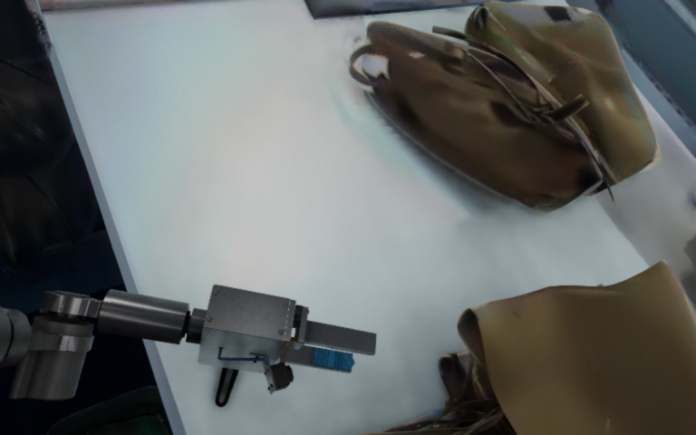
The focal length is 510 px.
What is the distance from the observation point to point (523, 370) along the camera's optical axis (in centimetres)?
61.3

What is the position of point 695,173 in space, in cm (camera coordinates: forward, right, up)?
(111.7, 76.8, 9.7)

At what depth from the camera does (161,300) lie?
0.523 meters

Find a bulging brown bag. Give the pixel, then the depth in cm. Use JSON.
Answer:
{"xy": [479, 138], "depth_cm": 84.1}

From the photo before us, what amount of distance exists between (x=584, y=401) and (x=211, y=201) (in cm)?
55.5

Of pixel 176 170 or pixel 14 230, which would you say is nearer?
pixel 176 170

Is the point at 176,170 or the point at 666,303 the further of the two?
the point at 176,170

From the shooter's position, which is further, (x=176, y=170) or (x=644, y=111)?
(x=644, y=111)

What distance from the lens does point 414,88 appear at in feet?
2.841

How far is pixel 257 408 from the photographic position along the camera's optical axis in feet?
2.054

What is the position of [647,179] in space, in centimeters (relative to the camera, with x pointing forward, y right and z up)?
(105.8, 62.7, 7.9)

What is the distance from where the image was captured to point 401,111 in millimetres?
881

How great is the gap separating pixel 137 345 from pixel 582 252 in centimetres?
108.2

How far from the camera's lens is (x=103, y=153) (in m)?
0.730

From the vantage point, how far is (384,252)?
78.7cm

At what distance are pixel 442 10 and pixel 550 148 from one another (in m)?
0.500

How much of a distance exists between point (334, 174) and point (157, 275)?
0.318m

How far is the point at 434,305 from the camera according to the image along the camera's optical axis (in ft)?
2.518
